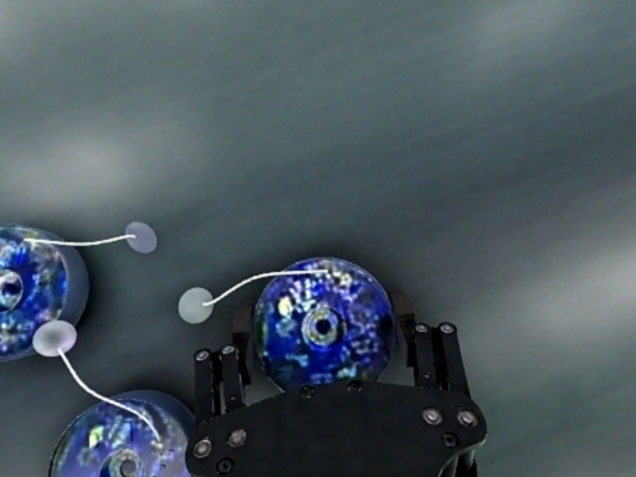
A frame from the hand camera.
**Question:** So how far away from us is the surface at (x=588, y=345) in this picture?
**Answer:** ~187 mm

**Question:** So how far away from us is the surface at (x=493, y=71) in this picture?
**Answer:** ~211 mm

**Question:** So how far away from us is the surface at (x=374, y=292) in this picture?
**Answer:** ~166 mm

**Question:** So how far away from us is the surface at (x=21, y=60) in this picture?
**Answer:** ~212 mm

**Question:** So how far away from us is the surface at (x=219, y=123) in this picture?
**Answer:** ~206 mm

